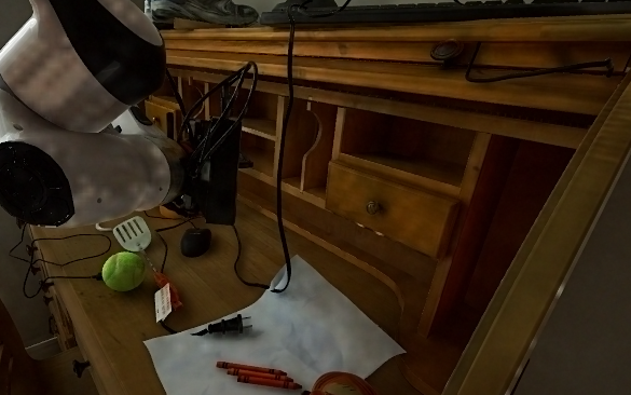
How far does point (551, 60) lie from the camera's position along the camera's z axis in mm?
304

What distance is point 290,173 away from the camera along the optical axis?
675 millimetres

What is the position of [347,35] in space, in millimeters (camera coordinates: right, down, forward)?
(41, -205, 432)

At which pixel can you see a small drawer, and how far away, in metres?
[426, 213], 0.425 metres

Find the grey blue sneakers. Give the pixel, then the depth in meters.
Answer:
(172,4), 0.756 meters

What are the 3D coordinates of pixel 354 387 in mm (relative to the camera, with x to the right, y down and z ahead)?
(41, 202, 335)

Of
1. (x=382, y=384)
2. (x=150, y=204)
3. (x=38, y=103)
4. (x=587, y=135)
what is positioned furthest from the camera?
(x=382, y=384)

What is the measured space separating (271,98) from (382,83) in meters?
0.505

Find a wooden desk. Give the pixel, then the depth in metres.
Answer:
(553, 95), 0.281 metres

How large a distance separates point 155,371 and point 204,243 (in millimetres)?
300

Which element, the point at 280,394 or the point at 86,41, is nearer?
the point at 86,41

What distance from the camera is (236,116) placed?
849 mm

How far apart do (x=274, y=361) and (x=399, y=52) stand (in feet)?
1.388

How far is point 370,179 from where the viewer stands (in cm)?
47.8

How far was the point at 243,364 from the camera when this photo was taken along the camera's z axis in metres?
0.417

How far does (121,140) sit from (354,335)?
372 millimetres

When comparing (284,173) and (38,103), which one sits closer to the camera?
(38,103)

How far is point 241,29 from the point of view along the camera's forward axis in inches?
23.80

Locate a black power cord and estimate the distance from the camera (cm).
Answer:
(290, 48), 47.0 cm

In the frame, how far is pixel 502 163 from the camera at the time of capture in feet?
1.465

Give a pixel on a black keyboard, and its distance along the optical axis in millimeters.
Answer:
(617, 4), 277 millimeters

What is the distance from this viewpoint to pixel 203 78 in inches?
31.05
